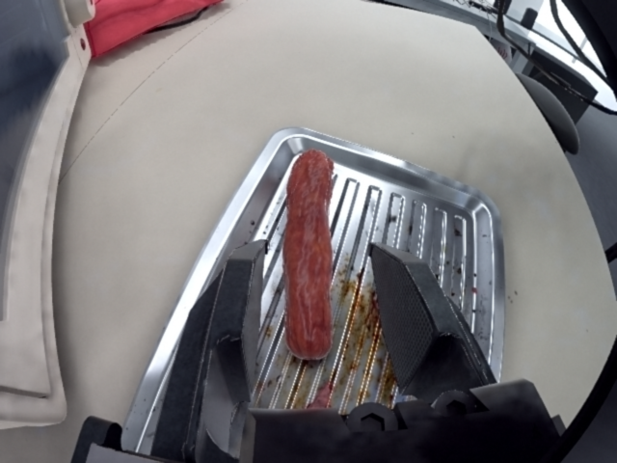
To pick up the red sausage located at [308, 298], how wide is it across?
0.02m
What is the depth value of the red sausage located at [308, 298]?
0.10m
